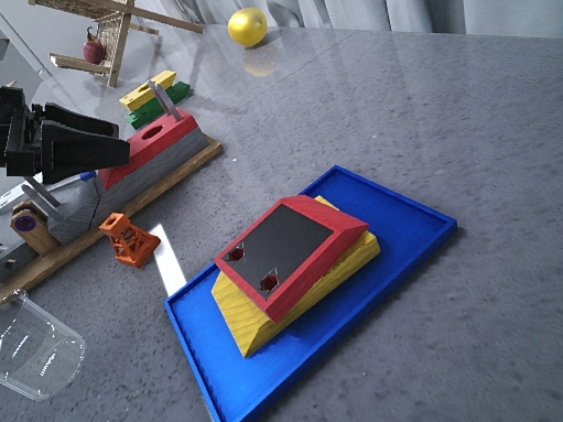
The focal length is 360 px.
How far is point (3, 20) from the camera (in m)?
1.69
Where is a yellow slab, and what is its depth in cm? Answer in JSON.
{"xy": [247, 314], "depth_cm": 19.6}
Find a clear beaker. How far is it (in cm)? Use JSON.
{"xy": [36, 370], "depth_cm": 21.5}
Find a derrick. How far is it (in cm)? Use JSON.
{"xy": [136, 249], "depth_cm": 29.5}
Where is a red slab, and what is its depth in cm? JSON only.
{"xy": [274, 284], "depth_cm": 19.4}
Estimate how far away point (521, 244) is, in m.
0.18
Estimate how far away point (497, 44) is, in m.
0.32
